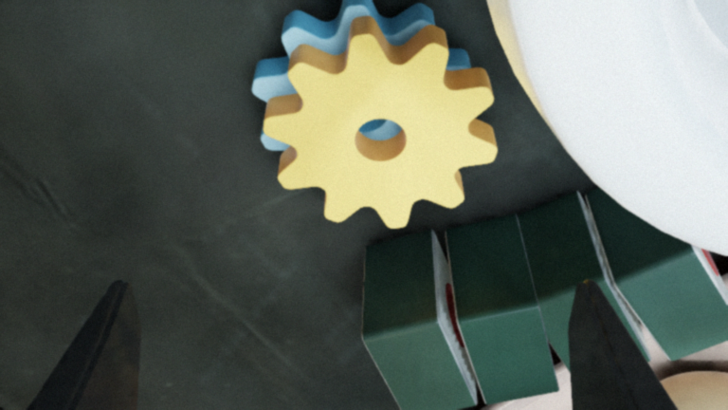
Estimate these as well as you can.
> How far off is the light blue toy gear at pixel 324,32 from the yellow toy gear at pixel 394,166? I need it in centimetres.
The distance is about 3.5 cm.
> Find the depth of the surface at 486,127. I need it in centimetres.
Looks like 18.6 cm.
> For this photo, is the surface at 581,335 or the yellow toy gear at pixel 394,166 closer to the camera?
The surface at 581,335, I think.
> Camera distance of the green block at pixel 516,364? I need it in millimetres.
I'd estimate 204 mm.
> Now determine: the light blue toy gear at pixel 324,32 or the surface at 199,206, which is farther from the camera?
I'd go with the surface at 199,206.
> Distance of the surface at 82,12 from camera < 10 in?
Yes
